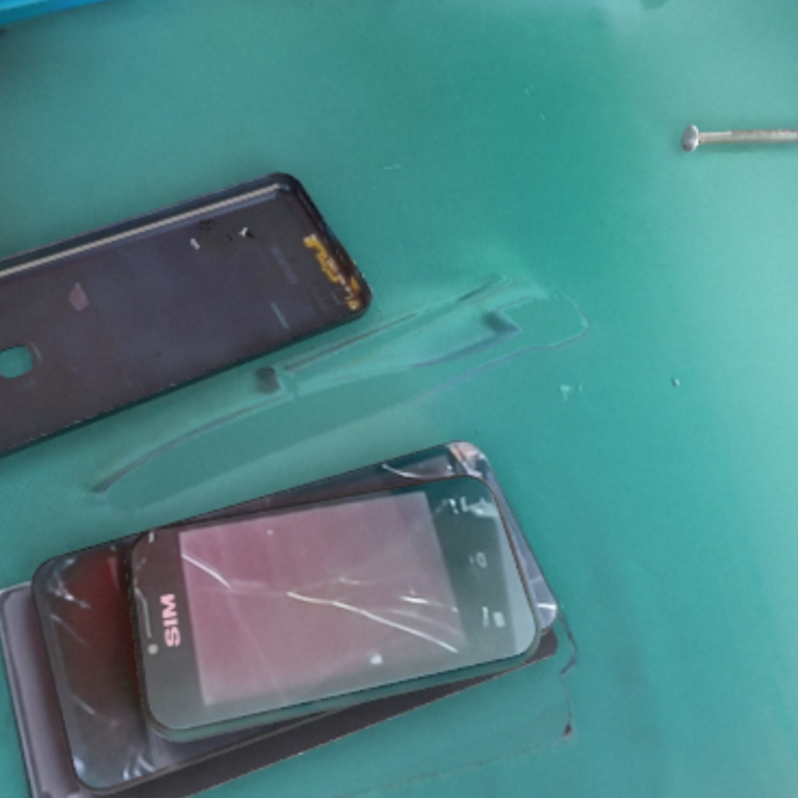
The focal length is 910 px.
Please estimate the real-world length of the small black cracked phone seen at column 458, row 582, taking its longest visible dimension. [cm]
I make the small black cracked phone seen at column 458, row 582 about 11.6 cm.

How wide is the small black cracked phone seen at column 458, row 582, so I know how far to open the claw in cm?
Maybe 6.3 cm.

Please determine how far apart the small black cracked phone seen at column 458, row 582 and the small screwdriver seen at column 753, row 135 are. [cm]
About 27.6 cm, straight-line.

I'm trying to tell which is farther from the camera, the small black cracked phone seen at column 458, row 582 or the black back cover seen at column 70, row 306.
The black back cover.

